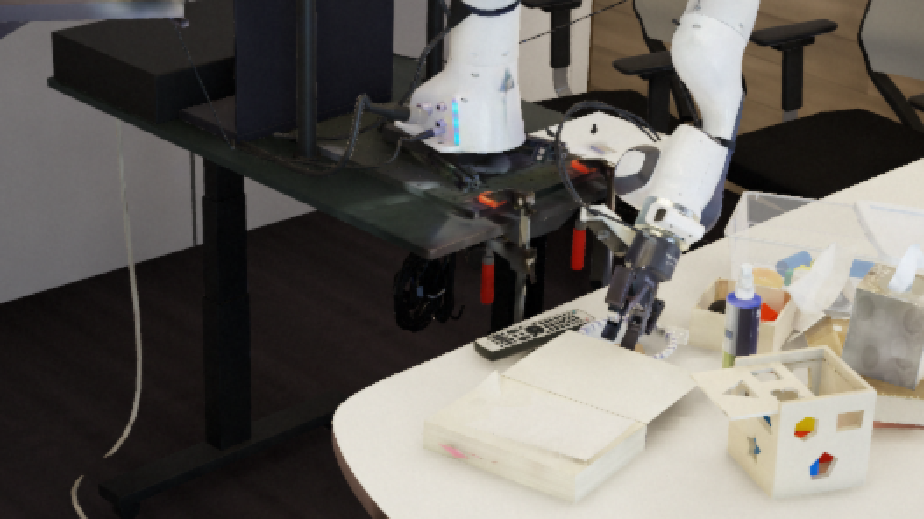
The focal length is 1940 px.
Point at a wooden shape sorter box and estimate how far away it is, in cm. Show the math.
Location: (849, 398)
Endpoints: (727, 432), (874, 409)
Size in the image = √((874 − 727)² + (432 − 409)²) = 149 px
True size ≈ 21.0 cm
Distance from the camera = focal length × true size ÷ size in the image = 1940 × 21.0 ÷ 149 = 273.4 cm
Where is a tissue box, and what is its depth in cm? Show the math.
Location: (905, 330)
Endpoints: (880, 380), (902, 291)
Size in the image = √((902 − 880)² + (380 − 291)²) = 92 px
True size ≈ 13.3 cm
Distance from the camera = focal length × true size ÷ size in the image = 1940 × 13.3 ÷ 92 = 280.5 cm
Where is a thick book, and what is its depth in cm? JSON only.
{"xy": [626, 370], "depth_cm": 277.9}
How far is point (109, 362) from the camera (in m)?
4.454
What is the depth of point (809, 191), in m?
4.337
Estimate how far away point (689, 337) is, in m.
2.945
